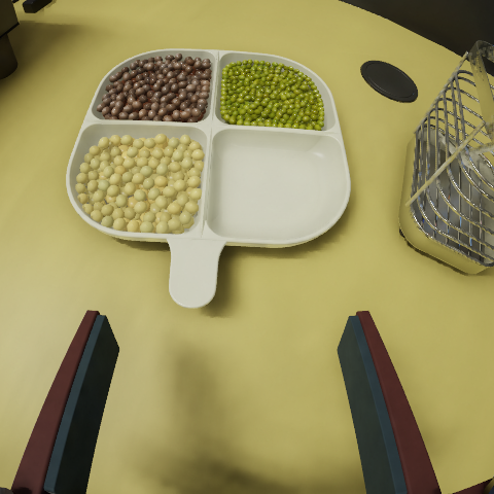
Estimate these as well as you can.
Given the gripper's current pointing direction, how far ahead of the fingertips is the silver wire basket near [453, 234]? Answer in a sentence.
Depth-wise, along the approach, the silver wire basket near [453, 234] lies in front of the fingers by 75 mm.
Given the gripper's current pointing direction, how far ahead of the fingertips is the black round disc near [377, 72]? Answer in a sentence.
Depth-wise, along the approach, the black round disc near [377, 72] lies in front of the fingers by 219 mm.
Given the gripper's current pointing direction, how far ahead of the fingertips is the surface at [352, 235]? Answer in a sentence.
Depth-wise, along the approach, the surface at [352, 235] lies in front of the fingers by 74 mm.
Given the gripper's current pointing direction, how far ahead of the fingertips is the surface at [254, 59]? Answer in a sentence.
Depth-wise, along the approach, the surface at [254, 59] lies in front of the fingers by 187 mm.
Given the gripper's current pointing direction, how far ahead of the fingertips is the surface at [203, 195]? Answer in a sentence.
Depth-wise, along the approach, the surface at [203, 195] lies in front of the fingers by 74 mm.
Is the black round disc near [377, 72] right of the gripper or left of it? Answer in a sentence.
To bring the tool in line with the black round disc near [377, 72], nudge it right.
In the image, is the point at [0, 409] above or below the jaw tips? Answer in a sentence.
In the image, the point at [0, 409] is below the jaw tips.
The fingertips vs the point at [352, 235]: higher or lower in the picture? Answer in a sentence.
The fingertips are lower in the picture.
